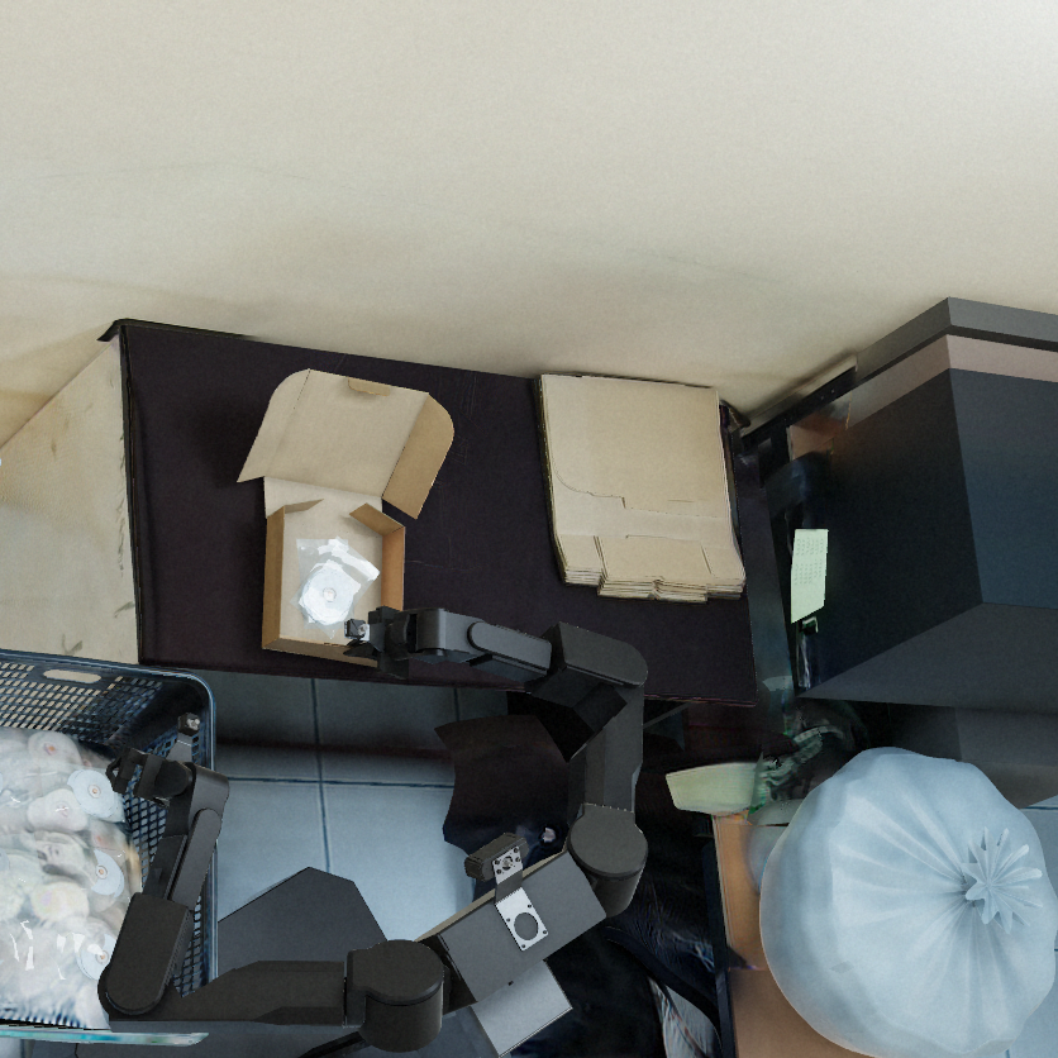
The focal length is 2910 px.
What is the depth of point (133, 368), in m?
4.506
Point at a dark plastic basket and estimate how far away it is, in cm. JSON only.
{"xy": [185, 696], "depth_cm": 442.6}
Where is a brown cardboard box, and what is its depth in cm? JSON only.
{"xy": [328, 468], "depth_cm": 456.4}
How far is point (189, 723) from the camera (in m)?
4.213
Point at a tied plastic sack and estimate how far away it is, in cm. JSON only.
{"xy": [897, 873], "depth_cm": 484.2}
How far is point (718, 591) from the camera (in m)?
4.893
